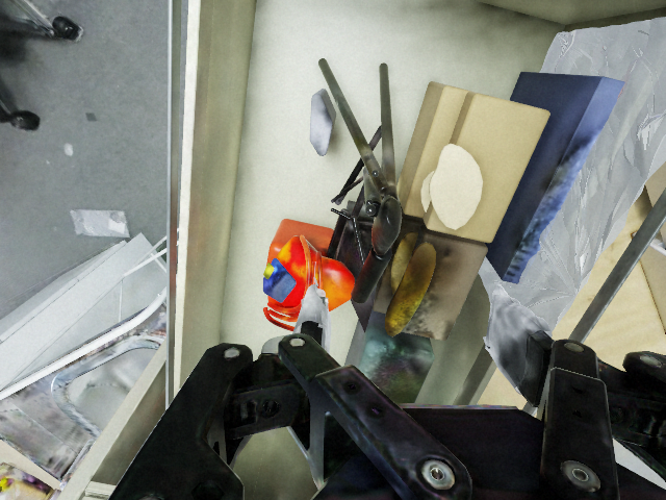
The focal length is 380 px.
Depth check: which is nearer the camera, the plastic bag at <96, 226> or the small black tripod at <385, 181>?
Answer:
The small black tripod
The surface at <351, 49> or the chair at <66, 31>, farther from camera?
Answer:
The chair at <66, 31>
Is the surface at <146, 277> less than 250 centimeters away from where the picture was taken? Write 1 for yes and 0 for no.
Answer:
1
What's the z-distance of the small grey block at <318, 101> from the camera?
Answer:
35.3 centimeters
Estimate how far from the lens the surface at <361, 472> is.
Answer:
7.5 centimeters
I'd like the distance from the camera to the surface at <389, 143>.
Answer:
30.9 centimeters
